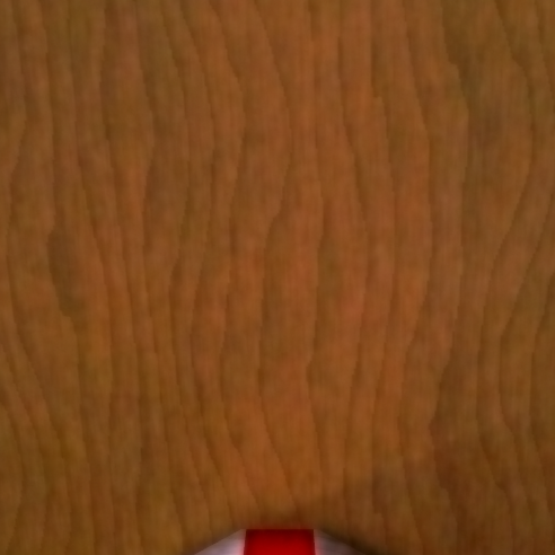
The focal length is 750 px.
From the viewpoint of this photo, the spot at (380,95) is 11.3 centimeters away.
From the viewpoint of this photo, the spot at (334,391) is 11.7 centimeters away.
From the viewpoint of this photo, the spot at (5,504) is 11.7 centimeters away.
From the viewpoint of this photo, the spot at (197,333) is 11.5 centimeters away.
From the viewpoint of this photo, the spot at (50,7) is 11.0 centimeters away.
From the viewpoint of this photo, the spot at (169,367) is 11.6 centimeters away.
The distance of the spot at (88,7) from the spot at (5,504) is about 7.6 centimeters.
